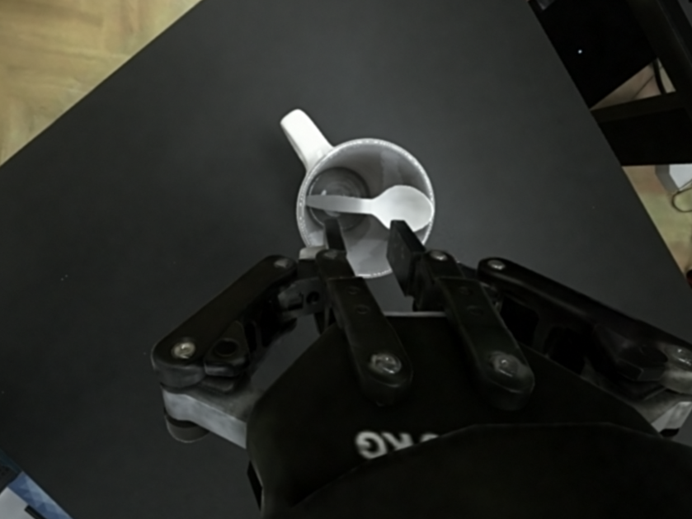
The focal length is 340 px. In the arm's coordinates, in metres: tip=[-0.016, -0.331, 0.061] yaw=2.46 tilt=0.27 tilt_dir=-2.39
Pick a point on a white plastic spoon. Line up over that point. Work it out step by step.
White plastic spoon: at (413, 211)
Going straight down, the gripper lands at: (326, 210)
Offset right in the picture ~ 0.046 m
Offset up in the picture ~ 0.009 m
Picture right, in the arm's axes = (cos(yaw), sin(yaw)) = (cos(2.46), sin(2.46)) = (-0.777, 0.630)
Picture up, in the arm's axes = (-sin(yaw), cos(yaw)) = (-0.630, -0.777)
Move = offset right * picture right + offset up * picture up = 0.046 * (-0.777, 0.630) + 0.009 * (-0.630, -0.777) = (-0.041, 0.022) m
Goal = tip + move = (-0.016, -0.331) + (-0.041, 0.022) = (-0.057, -0.309) m
Distance to move = sqrt((-0.041)**2 + 0.022**2) = 0.047 m
Lined up before moving (within 0.02 m)? 0.047 >= 0.02, so no
